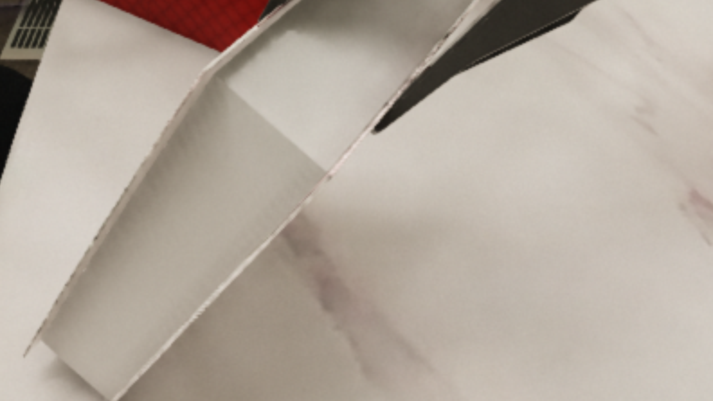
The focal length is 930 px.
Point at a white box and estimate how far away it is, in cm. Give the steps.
Location: (233, 202)
Opposite edges: (192, 86), (314, 195)
Apparent size = sqrt((314 - 192)^2 + (195 - 86)^2) = 164 px
Real size ≈ 4.3 cm
Depth = focal length * real size / apparent size = 930 * 4.3 / 164 = 24.4 cm
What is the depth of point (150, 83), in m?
0.572
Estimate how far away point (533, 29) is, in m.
0.244
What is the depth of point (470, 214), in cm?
51.2
